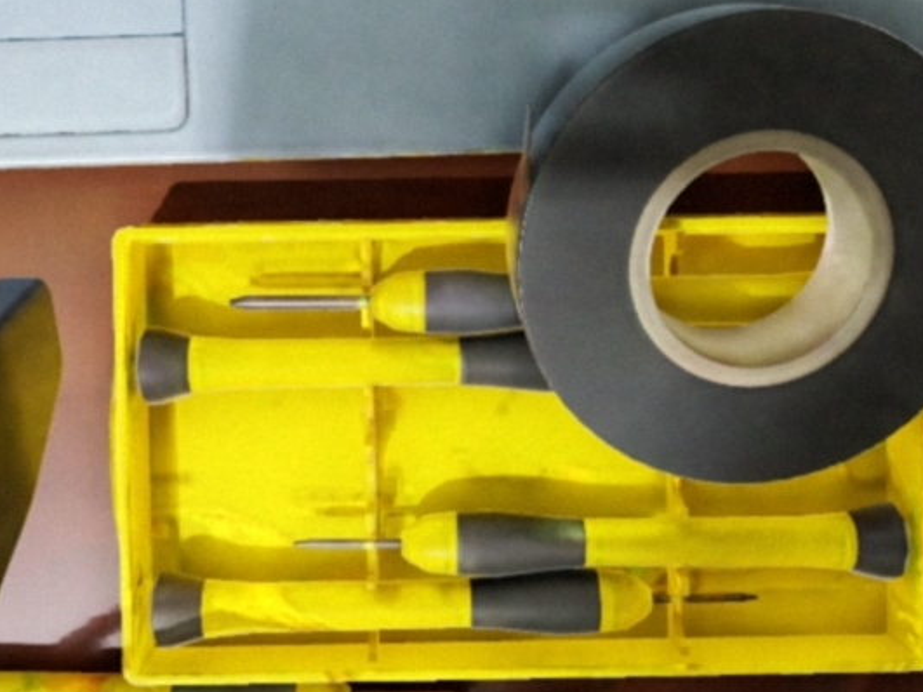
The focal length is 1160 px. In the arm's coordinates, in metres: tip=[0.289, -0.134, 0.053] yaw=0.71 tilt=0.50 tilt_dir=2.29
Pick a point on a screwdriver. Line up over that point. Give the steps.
Screwdriver: at (584, 543)
Going straight down, the gripper lands at: (466, 312)
Gap right in the image ≈ 0.019 m
Gap up in the image ≈ -0.039 m
Image right, in the arm's axes = (cos(yaw), sin(yaw)) = (cos(0.71), sin(0.71)) = (0.758, 0.652)
Image up, in the arm's axes = (-sin(yaw), cos(yaw)) = (-0.652, 0.758)
Move = gap right × image right + gap up × image up = 0.019 × (0.758, 0.652) + (-0.039) × (-0.652, 0.758) = (0.040, -0.017) m
Goal = tip + move = (0.289, -0.134) + (0.040, -0.017) = (0.329, -0.151) m
Length of the move = √(0.040² + (-0.017)²) = 0.043 m
Lined up to begin with (within 0.02 m)? 0.043 ≥ 0.02, so no
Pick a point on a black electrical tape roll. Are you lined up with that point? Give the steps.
Black electrical tape roll: at (800, 388)
Going straight down, the gripper lands at: (466, 312)
Gap right in the image ≈ 0.050 m
Gap up in the image ≈ -0.011 m
Image right, in the arm's axes = (cos(yaw), sin(yaw)) = (cos(0.71), sin(0.71)) = (0.758, 0.652)
Image up, in the arm's axes = (-sin(yaw), cos(yaw)) = (-0.652, 0.758)
Move = gap right × image right + gap up × image up = 0.050 × (0.758, 0.652) + (-0.011) × (-0.652, 0.758) = (0.045, 0.024) m
Goal = tip + move = (0.289, -0.134) + (0.045, 0.024) = (0.334, -0.110) m
Length of the move = √(0.045² + 0.024²) = 0.051 m
Lined up (within 0.02 m)? 0.051 ≥ 0.02, so no
